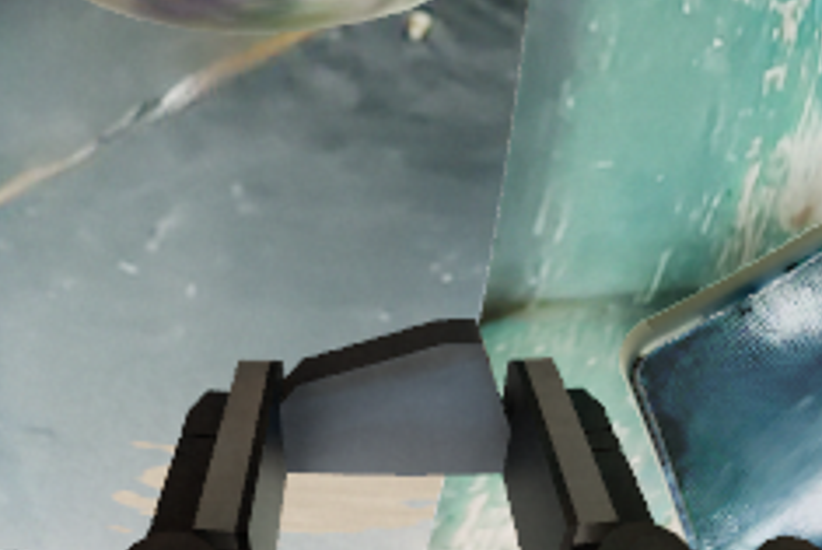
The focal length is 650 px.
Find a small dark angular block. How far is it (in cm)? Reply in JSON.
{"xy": [435, 415], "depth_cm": 9.8}
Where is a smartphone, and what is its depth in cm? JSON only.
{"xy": [743, 380], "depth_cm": 15.0}
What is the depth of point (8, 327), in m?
0.140
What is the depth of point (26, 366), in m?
0.144
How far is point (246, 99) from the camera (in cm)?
12.5
